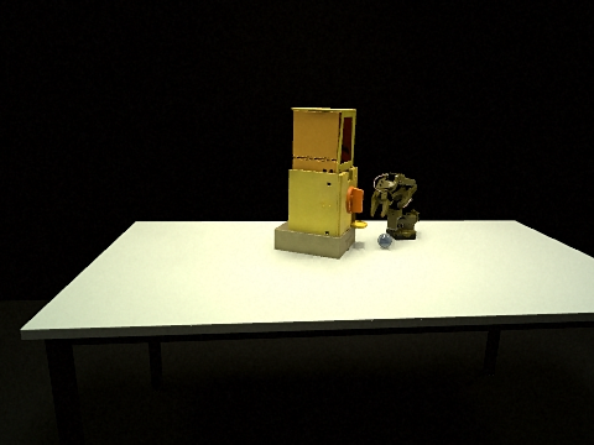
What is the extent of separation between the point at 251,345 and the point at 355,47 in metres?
1.787

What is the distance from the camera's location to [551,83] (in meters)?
2.715

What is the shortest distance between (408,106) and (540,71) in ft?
2.824

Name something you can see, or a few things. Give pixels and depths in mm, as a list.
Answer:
- rectangular block (293, 239): 1471 mm
- yellow vending machine (322, 193): 1405 mm

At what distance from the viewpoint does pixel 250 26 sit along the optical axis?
2.515 meters

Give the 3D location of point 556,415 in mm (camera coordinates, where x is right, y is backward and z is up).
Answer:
(1085, -1800, -811)

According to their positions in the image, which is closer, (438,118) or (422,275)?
(422,275)

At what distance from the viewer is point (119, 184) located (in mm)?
2695

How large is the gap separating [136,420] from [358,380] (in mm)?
954

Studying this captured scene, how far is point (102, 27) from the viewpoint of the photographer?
2468 millimetres

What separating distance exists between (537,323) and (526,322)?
7.6cm

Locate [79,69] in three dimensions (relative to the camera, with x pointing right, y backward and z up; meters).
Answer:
(-1.200, -2.516, 0.846)

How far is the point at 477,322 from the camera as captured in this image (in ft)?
3.450

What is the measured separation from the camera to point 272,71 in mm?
2585

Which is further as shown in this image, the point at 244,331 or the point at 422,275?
the point at 422,275

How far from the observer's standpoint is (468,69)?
265.9 centimetres

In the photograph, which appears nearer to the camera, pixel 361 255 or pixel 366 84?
pixel 361 255

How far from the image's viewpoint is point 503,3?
8.437 feet
